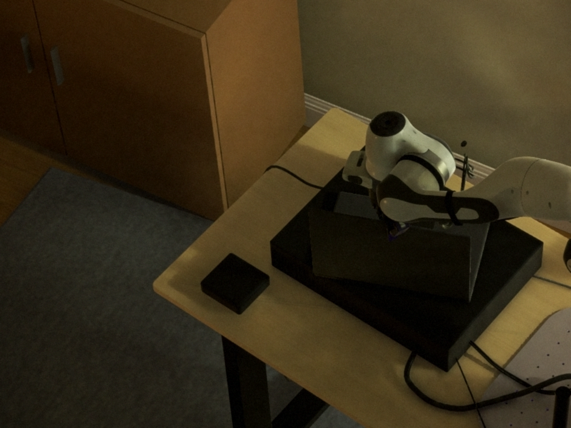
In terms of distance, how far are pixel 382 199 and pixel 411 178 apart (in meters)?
0.069

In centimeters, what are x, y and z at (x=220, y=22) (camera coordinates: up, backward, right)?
(49.1, -523.4, -16.7)

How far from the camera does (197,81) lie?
209.65 inches

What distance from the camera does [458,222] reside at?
149.94 inches

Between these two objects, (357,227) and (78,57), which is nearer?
(357,227)

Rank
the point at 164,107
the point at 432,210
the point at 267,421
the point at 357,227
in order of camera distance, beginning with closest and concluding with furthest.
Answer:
the point at 432,210
the point at 357,227
the point at 267,421
the point at 164,107

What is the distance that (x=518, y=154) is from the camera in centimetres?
563.2

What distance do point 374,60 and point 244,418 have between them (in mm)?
1192

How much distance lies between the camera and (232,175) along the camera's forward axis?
5679 mm

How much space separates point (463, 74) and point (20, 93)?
4.215 feet

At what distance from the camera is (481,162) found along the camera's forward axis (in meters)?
5.750

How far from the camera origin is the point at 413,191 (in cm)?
382.9

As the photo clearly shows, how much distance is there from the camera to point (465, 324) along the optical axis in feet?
14.061

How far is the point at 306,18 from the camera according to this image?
5697 millimetres

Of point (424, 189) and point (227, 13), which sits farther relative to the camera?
point (227, 13)

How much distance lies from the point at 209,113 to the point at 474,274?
4.208 ft

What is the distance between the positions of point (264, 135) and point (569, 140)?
0.875 meters

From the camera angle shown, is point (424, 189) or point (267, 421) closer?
point (424, 189)

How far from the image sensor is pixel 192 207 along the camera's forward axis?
5.802m

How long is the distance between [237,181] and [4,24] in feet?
2.552

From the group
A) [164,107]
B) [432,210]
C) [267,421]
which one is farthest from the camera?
[164,107]

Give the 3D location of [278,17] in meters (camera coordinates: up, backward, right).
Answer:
(0.534, -5.547, -0.019)

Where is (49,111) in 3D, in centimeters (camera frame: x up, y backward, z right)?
(29.4, -583.6, -67.5)
